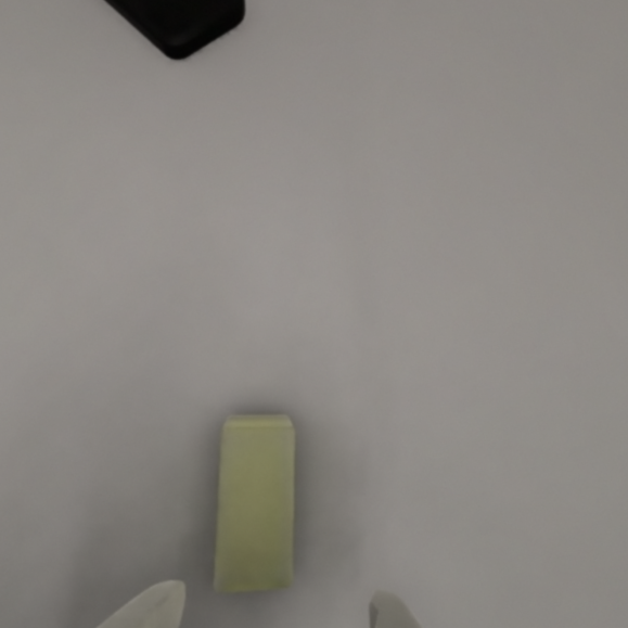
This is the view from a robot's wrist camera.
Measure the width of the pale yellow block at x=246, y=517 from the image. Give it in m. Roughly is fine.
About 0.02 m across.
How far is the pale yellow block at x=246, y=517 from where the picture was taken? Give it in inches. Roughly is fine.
Maybe 4 in.
